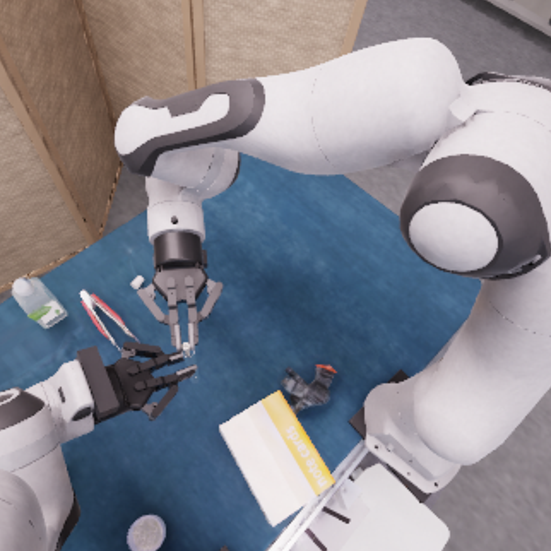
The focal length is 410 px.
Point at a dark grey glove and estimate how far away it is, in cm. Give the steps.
Pixel: (300, 396)
Opposite edges: (289, 391), (333, 376)
Apparent span = sqrt((333 - 289)**2 + (391 - 376)**2) = 46 px
Real span ~ 10.3 cm
Depth = focal length * real span / apparent span = 410 * 10.3 / 46 = 91.8 cm
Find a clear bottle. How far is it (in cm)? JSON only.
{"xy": [47, 317], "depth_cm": 84.1}
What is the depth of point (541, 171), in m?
0.30
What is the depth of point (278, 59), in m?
1.17
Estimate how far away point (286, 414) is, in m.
0.78
